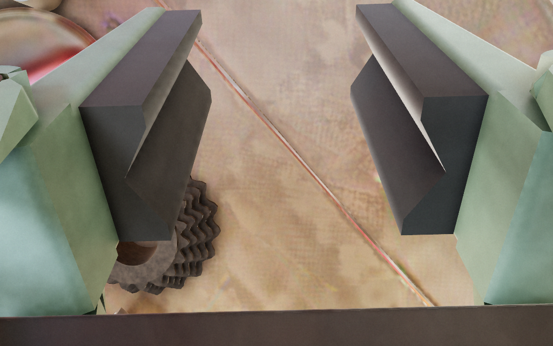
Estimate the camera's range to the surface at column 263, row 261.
226 mm

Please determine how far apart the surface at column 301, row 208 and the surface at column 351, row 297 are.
56 mm

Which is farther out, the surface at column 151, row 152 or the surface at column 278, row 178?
the surface at column 278, row 178

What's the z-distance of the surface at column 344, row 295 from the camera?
229 mm

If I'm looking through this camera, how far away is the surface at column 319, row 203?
220 mm

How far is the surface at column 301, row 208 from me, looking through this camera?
221 mm

